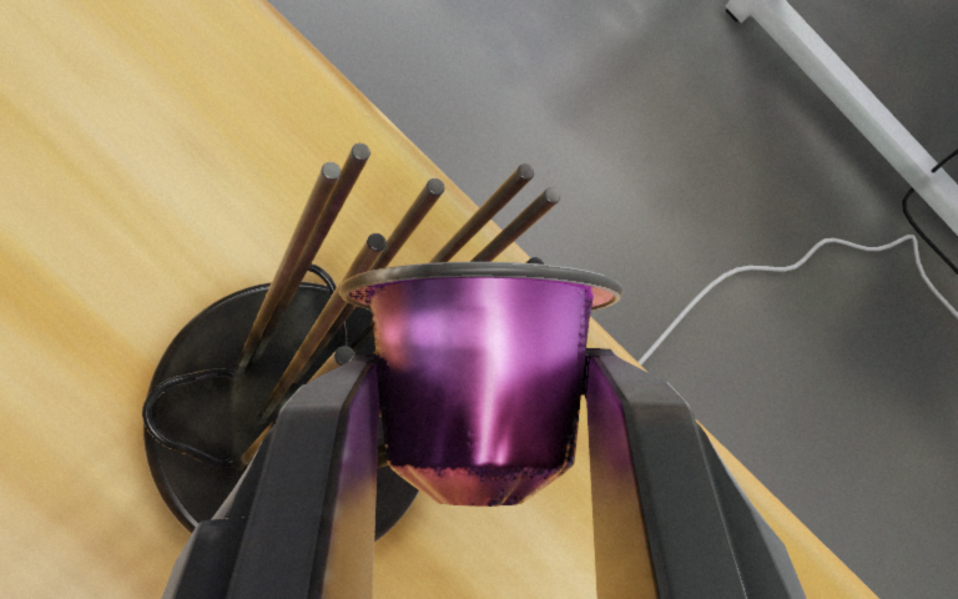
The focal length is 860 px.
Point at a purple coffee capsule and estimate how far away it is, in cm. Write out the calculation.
Location: (497, 355)
Edge pixels: (480, 262), (480, 506)
Apparent span = 506 − 262 = 244 px
True span ≈ 3.0 cm
Depth = focal length × true span / apparent span = 860 × 3.0 / 244 = 10.6 cm
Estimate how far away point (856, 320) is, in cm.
144.6
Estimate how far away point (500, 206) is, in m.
0.186
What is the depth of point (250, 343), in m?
0.276
